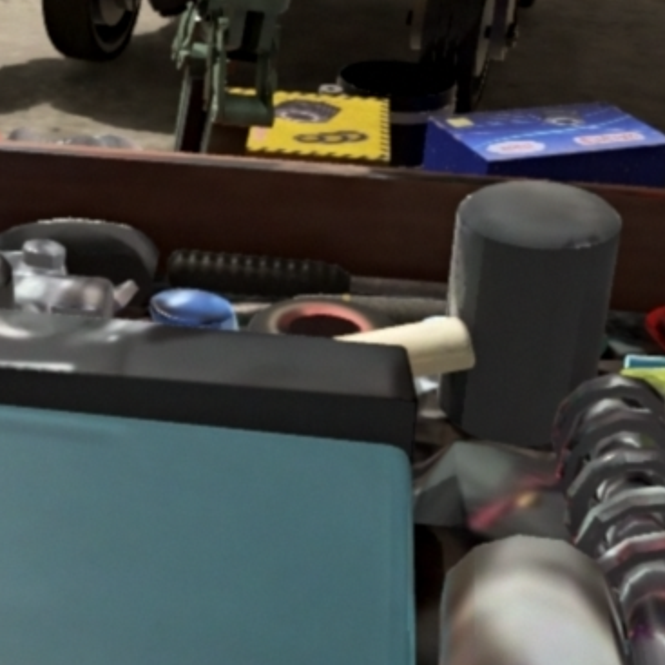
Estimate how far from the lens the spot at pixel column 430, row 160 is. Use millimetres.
989 millimetres

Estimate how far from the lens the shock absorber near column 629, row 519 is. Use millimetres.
424 millimetres

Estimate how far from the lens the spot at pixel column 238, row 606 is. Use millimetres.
371 millimetres

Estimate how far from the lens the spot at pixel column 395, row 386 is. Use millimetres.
465 millimetres

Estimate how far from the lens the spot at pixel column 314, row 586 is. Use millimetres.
382 millimetres

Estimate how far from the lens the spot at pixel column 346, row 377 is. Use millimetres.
468 millimetres

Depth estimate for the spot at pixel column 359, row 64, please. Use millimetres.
1080 millimetres

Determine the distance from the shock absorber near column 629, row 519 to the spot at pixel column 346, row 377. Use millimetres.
104 millimetres

